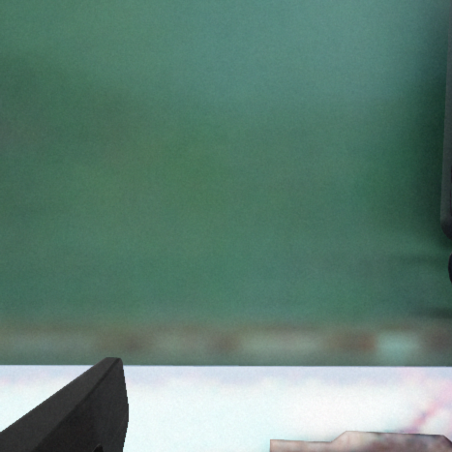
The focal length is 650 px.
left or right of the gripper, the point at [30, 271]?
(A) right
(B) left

B

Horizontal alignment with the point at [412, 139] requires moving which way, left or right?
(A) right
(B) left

A

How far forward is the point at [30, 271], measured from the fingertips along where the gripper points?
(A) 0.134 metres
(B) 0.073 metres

B

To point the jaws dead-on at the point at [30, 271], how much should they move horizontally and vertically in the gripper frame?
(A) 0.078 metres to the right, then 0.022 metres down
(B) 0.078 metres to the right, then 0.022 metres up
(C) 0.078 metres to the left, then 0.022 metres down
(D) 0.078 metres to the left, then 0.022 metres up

C

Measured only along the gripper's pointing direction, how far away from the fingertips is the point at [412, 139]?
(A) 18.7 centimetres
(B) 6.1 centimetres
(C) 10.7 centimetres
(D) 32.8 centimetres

C

